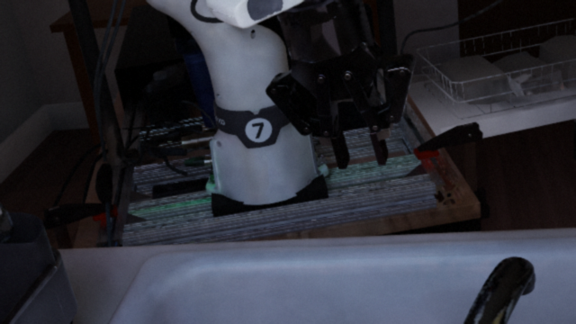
the spot at (226, 166) behind the spot at (546, 264) (depth) (centimetres) ... 28
the spot at (157, 127) behind the faucet spout at (516, 279) (depth) (centimetres) ... 89
the spot at (354, 317) behind the spot at (210, 7) (depth) (centimetres) ... 27
the spot at (283, 181) behind the spot at (399, 84) (depth) (centimetres) ... 44
